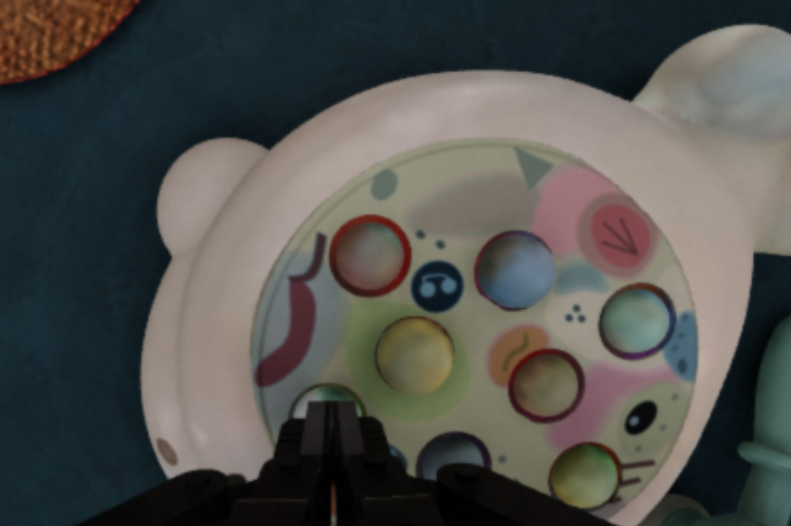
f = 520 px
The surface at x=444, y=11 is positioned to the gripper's right.
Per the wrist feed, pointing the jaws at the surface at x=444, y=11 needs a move up.
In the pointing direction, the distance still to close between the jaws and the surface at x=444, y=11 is 70 mm.
